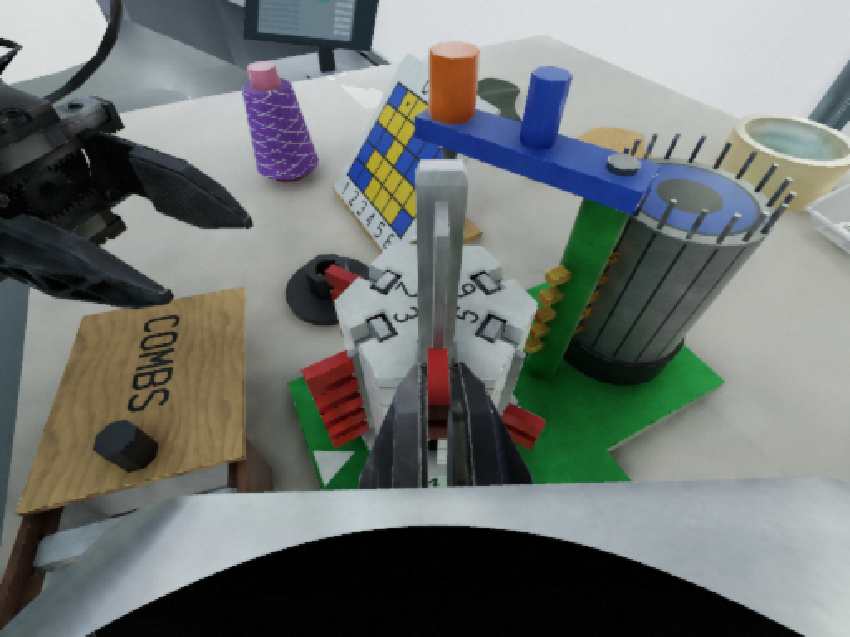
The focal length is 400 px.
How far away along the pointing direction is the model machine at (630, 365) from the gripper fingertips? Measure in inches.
Roughly 3.1 in ahead of the tips.
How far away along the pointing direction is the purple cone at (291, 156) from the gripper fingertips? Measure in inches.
Roughly 12.8 in ahead of the tips.
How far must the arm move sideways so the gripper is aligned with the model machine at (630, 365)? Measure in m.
0.118 m right or so.
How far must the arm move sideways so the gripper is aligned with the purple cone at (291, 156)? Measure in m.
Roughly 0.137 m left.
